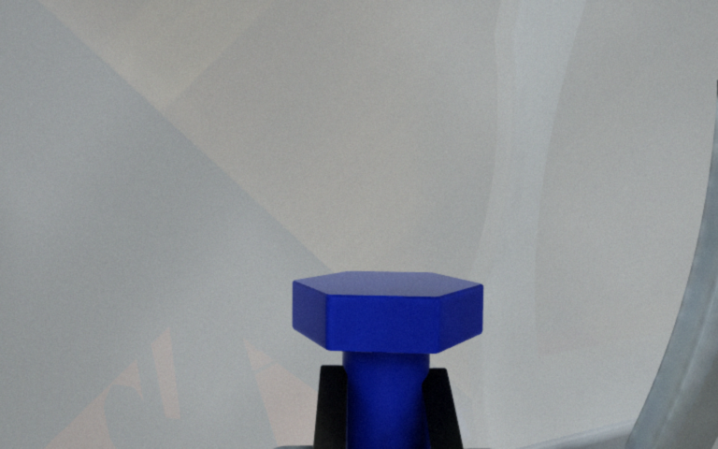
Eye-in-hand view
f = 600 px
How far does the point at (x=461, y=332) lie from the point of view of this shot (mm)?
Approximately 144 millimetres.

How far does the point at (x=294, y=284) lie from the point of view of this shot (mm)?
Approximately 157 millimetres.

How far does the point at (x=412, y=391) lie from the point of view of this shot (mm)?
Approximately 148 millimetres.

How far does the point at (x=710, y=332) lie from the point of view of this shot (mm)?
Approximately 128 millimetres.

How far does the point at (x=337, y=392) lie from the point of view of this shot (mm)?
Approximately 145 millimetres.

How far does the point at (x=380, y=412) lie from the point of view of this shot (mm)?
Approximately 147 millimetres.

